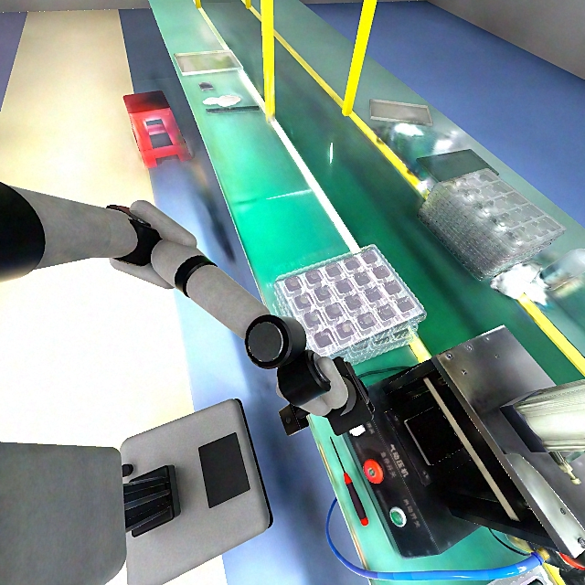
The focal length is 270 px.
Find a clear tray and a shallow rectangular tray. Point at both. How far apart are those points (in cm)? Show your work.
Clear tray: at (340, 304), depth ~ 66.8 cm
Shallow rectangular tray: at (384, 112), depth ~ 138.3 cm
Offset in the image plane ~ 102.7 cm
Depth offset = 138.3 - 66.8 = 71.5 cm
Distance = sqrt(offset in the image plane**2 + depth offset**2) = sqrt(102.7**2 + 71.5**2) = 125.1 cm
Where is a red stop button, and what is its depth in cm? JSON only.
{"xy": [373, 465], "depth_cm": 50.9}
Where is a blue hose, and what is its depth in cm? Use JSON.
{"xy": [417, 575], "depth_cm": 40.2}
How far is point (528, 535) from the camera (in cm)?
32.4
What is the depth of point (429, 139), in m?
1.280
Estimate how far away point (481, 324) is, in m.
0.783
